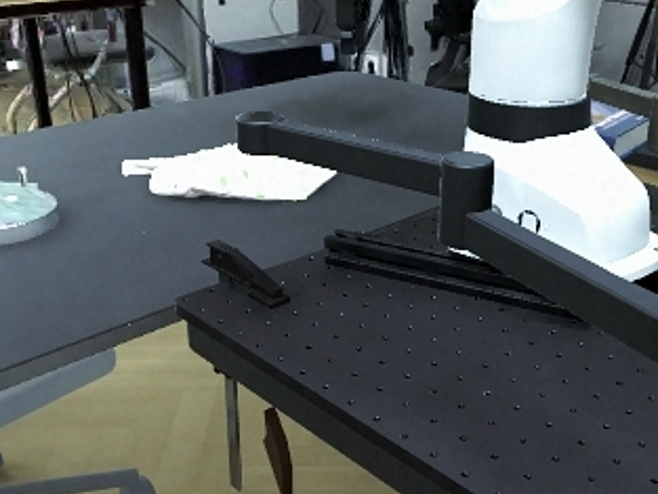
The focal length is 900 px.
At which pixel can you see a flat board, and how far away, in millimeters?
[24, 204], 1100 millimeters

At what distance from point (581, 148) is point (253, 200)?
1.614ft

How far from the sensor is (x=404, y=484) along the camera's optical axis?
25.15 inches

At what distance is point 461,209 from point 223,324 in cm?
27.9

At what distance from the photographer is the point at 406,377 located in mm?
720

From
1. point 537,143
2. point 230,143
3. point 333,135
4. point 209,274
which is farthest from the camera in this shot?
point 230,143

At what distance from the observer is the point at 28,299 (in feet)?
2.977

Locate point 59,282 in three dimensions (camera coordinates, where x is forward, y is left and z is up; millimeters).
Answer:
(943, 275, -38)

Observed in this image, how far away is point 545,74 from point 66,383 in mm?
922

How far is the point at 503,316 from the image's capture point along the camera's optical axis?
81.2 cm

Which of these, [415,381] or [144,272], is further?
[144,272]

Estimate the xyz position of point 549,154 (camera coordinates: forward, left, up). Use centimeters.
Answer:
(79.6, -19.8, 8.3)

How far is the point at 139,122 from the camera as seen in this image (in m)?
1.531

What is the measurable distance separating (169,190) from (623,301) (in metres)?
0.784

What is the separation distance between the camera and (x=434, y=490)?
613mm

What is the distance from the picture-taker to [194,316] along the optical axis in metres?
0.826

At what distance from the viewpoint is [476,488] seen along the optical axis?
581 millimetres
